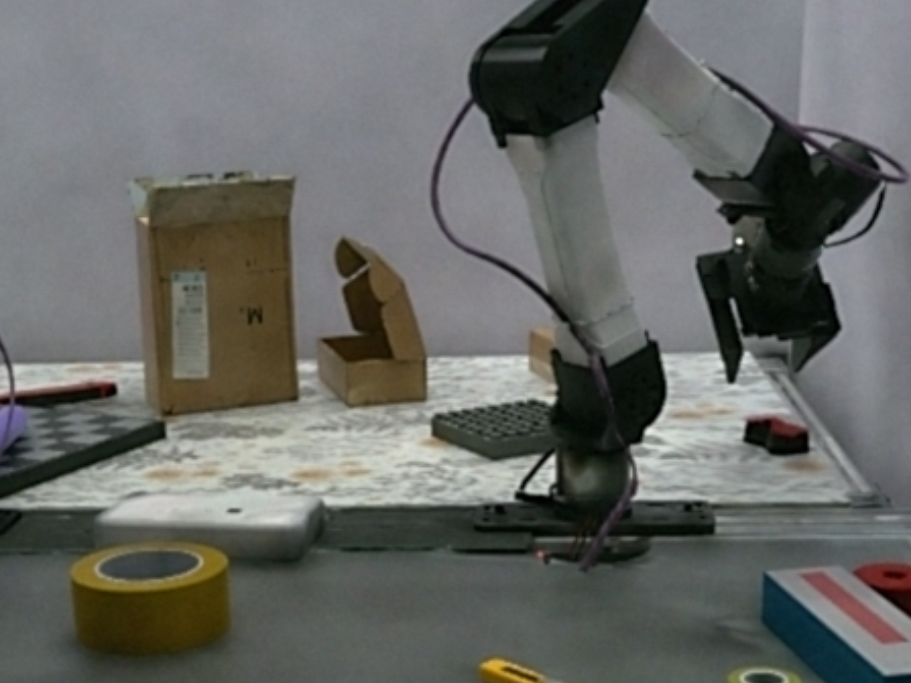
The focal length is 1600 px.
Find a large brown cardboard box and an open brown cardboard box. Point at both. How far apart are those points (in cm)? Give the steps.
Large brown cardboard box: at (230, 249), depth: about 177.4 cm
Open brown cardboard box: at (399, 375), depth: about 181.3 cm
Difference in the image plane: about 23.2 cm
Depth difference = 181.3 - 177.4 = 3.9 cm
Distance = sqrt(difference in the image plane^2 + depth difference^2) = sqrt(23.2^2 + 3.9^2) = 23.5 cm
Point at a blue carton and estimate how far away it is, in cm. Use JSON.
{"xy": [861, 625], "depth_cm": 99.9}
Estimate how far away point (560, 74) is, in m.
1.175
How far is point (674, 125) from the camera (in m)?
1.281
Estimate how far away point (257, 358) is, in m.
1.824
